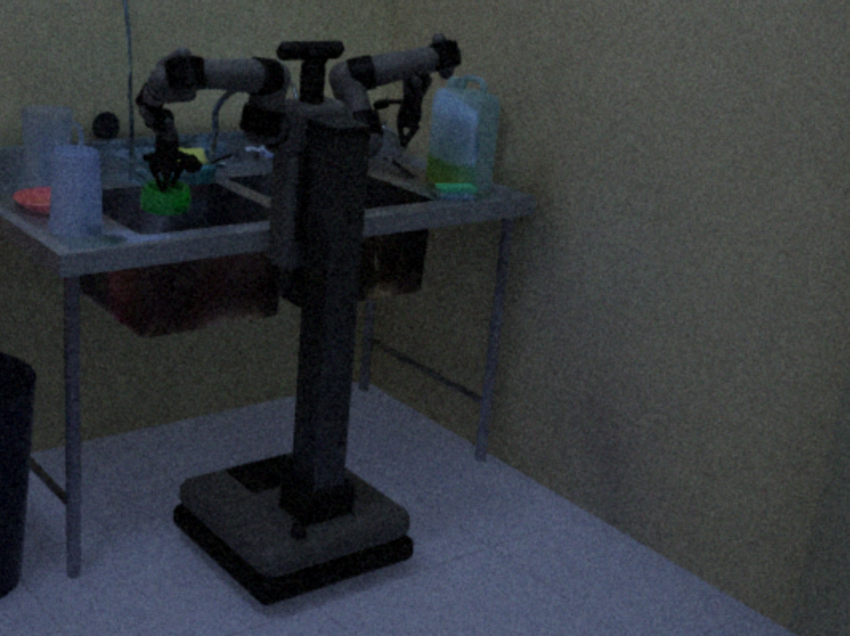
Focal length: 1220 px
> The plastic pitcher at [80, 206] width? Measure in m. Reply in plain English.
I'd estimate 0.12 meters.
> Give me a length estimate for the plastic pitcher at [80, 206]. Measure in m. Reply in plain English.
Roughly 0.23 meters at its longest.
> Is the green scrub brush at [469, 190] nearer to the camera than the green lid, or the other way round? Reply in plain English.
The closer one is the green lid.
